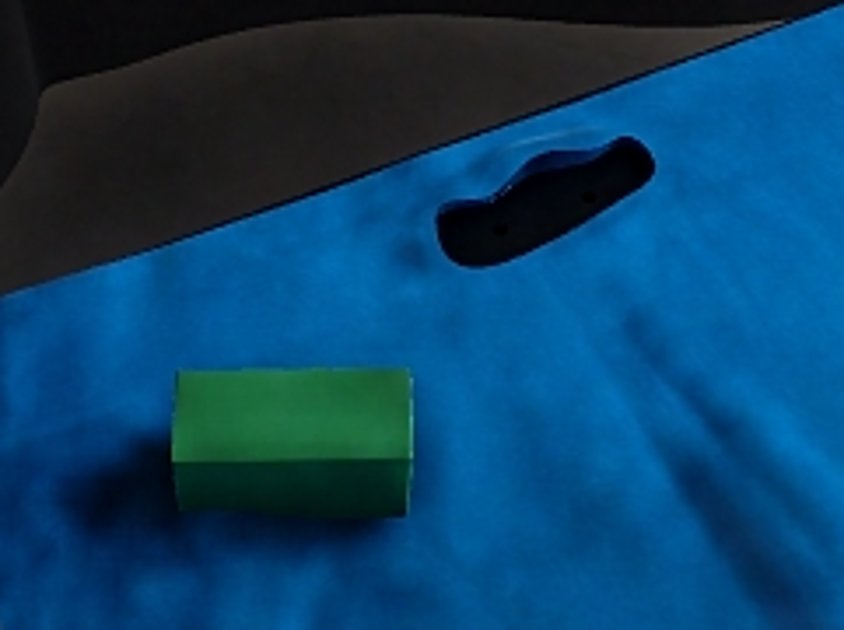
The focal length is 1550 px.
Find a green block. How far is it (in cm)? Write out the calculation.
Position in the image: (260, 463)
Opposite edges: (172, 442), (412, 442)
Span in pixels = 412 − 172 = 240 px
Actual span ≈ 5.9 cm
Depth = focal length × actual span ÷ span in pixels = 1550 × 5.9 ÷ 240 = 38.1 cm
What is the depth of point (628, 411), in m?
0.417
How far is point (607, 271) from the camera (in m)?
0.441
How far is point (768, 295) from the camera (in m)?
0.435
